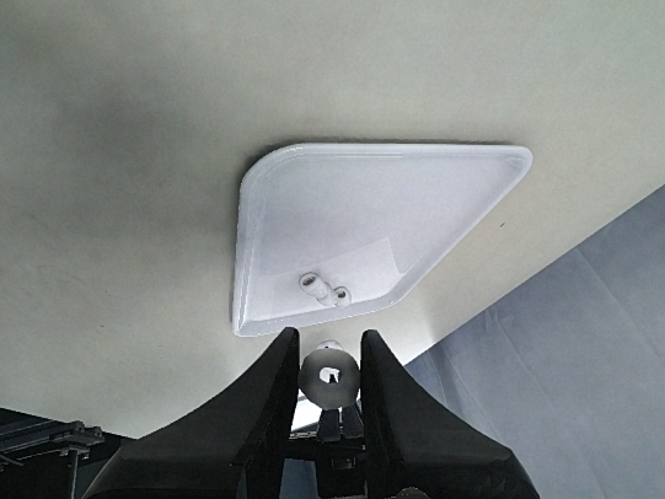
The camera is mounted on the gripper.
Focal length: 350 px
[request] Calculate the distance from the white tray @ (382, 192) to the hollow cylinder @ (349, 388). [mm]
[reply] 139mm.
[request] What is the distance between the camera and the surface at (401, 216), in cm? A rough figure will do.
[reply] 25cm.
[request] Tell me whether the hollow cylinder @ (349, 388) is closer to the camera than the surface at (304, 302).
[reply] Yes.
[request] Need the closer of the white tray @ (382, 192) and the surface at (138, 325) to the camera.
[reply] The white tray @ (382, 192).
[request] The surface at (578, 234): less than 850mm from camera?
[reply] Yes.
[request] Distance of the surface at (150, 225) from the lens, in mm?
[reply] 194mm.
